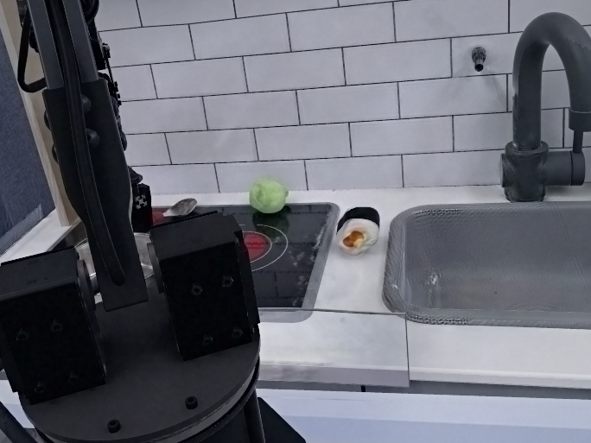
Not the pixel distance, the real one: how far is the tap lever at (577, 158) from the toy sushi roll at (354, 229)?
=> 21.3 cm
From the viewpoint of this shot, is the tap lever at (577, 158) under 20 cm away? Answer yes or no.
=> no
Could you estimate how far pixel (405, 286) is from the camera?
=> 60.9 cm
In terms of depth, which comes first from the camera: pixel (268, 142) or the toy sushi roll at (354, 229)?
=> the toy sushi roll at (354, 229)
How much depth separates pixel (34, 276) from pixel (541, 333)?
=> 21.0 cm
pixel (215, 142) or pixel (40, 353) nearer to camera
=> pixel (40, 353)
